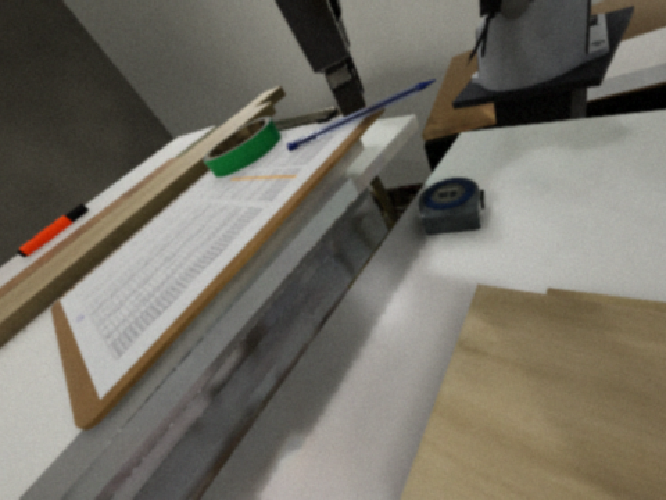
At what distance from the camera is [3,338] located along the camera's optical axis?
0.964ft

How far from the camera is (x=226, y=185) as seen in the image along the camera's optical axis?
0.325 metres

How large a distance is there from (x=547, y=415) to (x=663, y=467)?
0.142 feet

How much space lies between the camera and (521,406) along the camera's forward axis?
17.9 centimetres

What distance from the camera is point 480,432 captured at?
178 millimetres

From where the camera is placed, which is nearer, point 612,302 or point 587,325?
point 587,325

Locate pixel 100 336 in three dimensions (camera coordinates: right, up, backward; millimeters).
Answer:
(-164, -60, -211)

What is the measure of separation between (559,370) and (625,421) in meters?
0.033

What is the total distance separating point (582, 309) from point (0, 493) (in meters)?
0.342

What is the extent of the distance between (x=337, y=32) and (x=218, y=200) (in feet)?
0.595

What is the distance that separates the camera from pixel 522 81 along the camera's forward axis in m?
0.472

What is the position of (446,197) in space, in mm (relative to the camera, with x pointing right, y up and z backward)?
(123, 58, -345)

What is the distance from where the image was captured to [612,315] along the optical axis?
192 mm

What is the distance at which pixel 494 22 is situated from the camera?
0.456m

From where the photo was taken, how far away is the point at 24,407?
0.199m

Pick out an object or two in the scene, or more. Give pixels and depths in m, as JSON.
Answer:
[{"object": "orange highlighter", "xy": [65, 220], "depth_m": 0.505}, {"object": "green masking tape roll", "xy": [244, 153], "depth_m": 0.332}, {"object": "long board", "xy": [201, 350], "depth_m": 0.199}, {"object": "blue pen", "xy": [400, 95], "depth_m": 0.270}, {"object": "clipboard", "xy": [131, 327], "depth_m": 0.202}]

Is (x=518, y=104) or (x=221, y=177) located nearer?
(x=221, y=177)

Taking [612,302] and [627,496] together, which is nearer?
[627,496]
